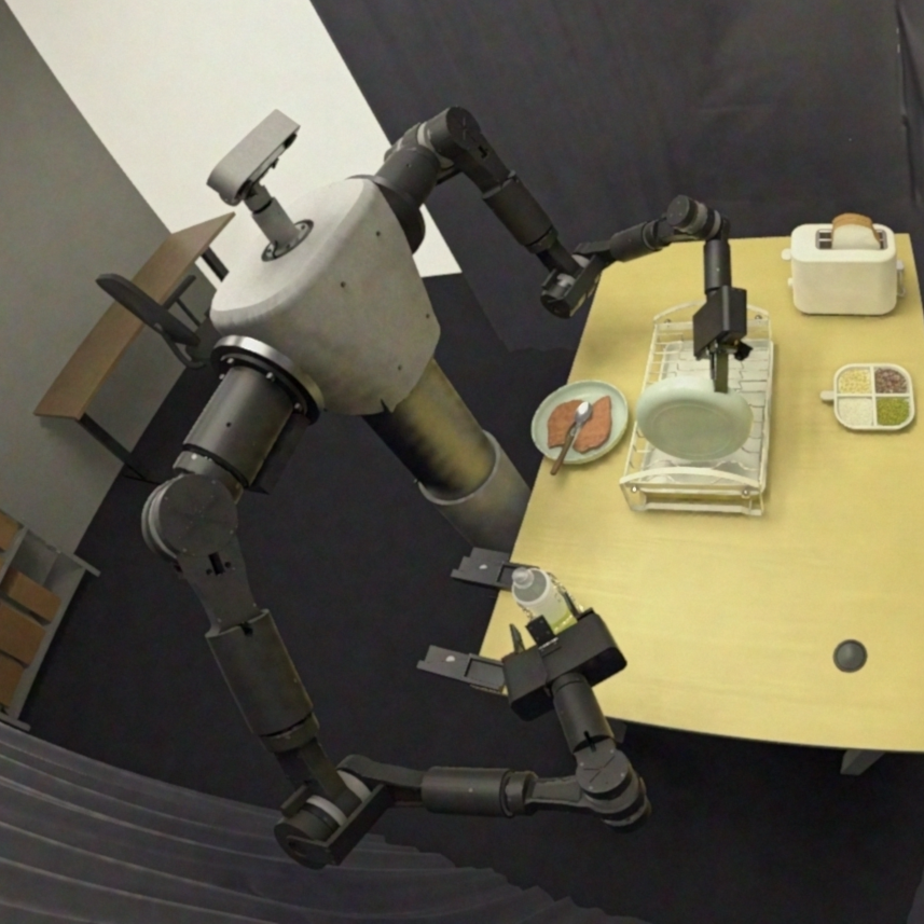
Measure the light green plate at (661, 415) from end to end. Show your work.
True size ≈ 19.7 cm
Edges: (636, 418), (753, 418)
Apparent size = 753 - 636 = 117 px
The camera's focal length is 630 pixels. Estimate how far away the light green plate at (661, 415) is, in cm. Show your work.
Depth = focal length × true size / apparent size = 630 × 19.7 / 117 = 106.1 cm
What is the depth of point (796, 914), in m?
1.07
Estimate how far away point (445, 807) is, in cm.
61.2
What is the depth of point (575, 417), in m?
1.29
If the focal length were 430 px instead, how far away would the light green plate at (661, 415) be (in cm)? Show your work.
Depth = focal length × true size / apparent size = 430 × 19.7 / 117 = 72.4 cm
